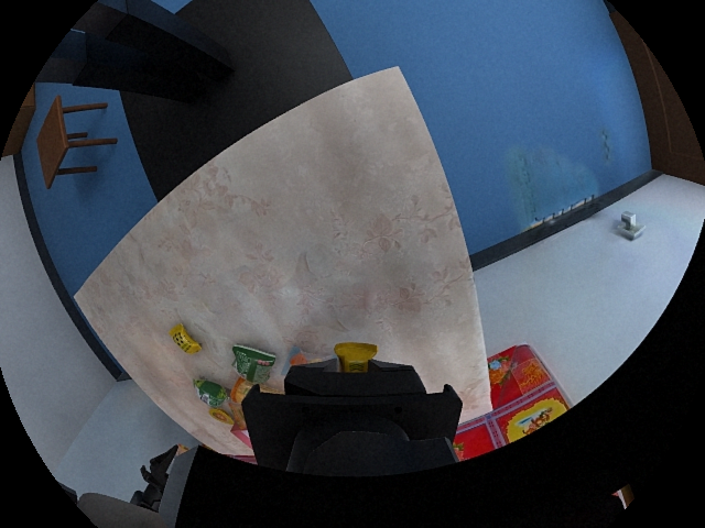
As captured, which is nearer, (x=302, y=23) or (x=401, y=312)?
(x=401, y=312)

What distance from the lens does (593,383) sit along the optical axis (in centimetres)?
27.2

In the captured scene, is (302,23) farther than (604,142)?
No

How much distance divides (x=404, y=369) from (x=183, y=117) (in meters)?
0.711

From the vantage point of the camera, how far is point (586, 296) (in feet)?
1.424

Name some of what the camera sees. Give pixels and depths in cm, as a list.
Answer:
- green snack packet (248, 360): 27.0 cm
- yellow wrapped candy (175, 333): 27.5 cm

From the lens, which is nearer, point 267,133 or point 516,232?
point 267,133

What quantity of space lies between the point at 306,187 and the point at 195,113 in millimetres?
523

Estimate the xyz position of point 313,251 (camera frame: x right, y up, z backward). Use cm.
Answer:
(-3.7, 1.2, -23.9)

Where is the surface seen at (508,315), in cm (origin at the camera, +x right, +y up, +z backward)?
(39.0, -12.8, -54.2)

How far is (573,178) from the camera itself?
0.708m

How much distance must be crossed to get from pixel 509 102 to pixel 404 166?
806 millimetres

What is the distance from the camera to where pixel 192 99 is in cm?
43.8

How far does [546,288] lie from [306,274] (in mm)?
639

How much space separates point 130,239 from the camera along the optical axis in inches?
9.29

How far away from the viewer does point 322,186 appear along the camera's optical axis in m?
0.215

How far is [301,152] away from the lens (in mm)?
203

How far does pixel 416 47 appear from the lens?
57.8 cm
